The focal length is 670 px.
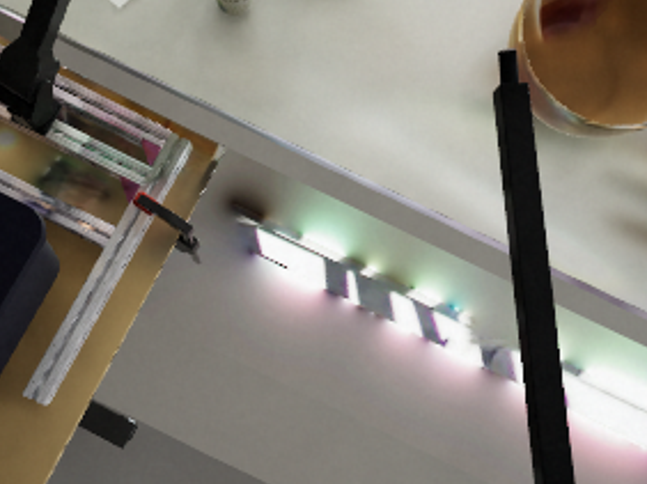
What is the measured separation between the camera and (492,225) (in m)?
1.174

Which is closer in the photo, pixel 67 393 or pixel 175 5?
pixel 67 393

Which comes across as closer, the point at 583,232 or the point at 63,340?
the point at 63,340

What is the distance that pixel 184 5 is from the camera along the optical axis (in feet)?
3.887

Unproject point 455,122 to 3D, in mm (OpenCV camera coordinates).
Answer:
(229, -209, 1201)

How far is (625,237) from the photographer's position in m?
1.197

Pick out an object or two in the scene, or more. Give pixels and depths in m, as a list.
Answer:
- wooden bowl (581, 67): 1.234 m

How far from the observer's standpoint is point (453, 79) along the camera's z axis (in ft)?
3.989

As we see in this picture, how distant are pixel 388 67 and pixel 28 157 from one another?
25.96 inches

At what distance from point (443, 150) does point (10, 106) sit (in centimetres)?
72.2

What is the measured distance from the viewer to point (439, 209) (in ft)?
3.833

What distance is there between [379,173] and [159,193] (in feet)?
1.251

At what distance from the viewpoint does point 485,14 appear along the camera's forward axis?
1.246 metres

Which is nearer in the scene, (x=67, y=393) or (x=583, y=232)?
(x=67, y=393)

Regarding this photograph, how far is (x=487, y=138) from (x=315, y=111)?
12.03 inches

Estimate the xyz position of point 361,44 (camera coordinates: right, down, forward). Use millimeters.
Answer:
(65, -351, 1209)

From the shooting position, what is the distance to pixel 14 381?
1098mm

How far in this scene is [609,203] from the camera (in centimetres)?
120.6
